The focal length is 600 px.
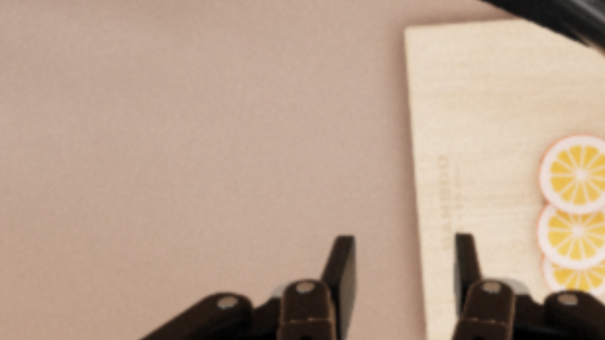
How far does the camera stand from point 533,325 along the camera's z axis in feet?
0.453

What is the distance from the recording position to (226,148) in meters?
0.443

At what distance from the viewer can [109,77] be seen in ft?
1.463

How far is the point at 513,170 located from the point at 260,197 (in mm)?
182

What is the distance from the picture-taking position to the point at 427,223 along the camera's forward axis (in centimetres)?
40.8

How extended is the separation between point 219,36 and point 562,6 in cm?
38.7

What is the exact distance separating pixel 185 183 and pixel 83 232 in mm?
86

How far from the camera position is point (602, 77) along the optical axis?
36.0cm

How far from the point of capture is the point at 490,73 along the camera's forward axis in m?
0.374

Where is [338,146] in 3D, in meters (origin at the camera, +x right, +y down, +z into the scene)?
(0.029, -0.017, 0.427)

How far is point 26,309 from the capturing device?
1.661 feet

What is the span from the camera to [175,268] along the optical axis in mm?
475

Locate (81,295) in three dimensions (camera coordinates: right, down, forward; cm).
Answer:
(-15.8, 9.4, 49.5)
